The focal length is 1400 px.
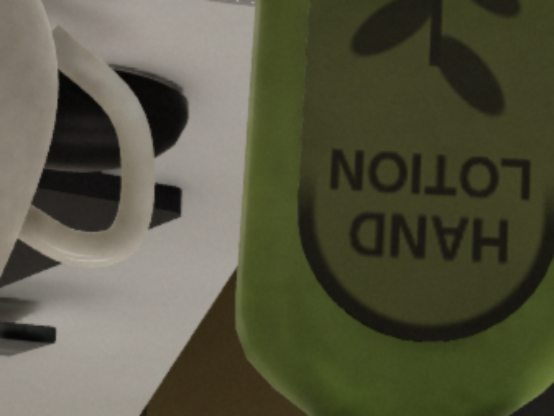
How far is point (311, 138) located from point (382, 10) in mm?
18

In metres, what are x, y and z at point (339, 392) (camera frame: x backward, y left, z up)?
(-0.161, -0.007, -0.021)

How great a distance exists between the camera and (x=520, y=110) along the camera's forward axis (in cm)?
17.0

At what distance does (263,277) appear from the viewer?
0.163 metres

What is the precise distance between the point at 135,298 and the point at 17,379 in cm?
42.9

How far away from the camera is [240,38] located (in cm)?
50.3

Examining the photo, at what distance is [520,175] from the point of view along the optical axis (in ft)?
0.552

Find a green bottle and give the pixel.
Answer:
(380, 148)

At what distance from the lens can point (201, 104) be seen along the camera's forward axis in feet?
1.871

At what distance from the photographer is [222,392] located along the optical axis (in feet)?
6.177

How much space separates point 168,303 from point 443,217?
810mm

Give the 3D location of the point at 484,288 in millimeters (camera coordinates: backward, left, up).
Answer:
(-164, -24, -9)

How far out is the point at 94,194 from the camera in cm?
65.7

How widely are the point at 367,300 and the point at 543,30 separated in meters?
0.040

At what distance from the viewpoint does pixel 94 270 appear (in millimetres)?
869

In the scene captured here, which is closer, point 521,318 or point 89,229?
point 521,318
